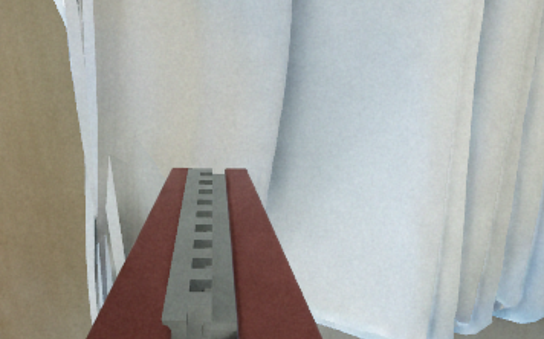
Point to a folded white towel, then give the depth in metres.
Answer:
[350, 194], 0.149 metres

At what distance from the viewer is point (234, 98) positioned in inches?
4.78

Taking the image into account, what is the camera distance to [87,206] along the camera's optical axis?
100mm

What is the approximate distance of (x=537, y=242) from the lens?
6.30 inches

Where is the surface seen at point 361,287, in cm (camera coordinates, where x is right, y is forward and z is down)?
(2.9, 15.6, 4.2)

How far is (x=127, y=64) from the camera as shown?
0.284ft

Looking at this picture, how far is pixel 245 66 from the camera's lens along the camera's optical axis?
0.398 feet

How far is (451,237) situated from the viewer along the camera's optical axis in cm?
14.5

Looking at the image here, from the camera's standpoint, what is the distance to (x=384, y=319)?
0.155 meters

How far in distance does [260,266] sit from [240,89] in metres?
0.087

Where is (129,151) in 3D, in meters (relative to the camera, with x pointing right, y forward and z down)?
(-0.034, 0.093, -0.004)

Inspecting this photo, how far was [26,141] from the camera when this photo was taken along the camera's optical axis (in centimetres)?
41.0

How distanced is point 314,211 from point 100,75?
0.095 m

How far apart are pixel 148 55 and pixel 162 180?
0.104 feet

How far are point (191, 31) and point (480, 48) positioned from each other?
0.083 metres
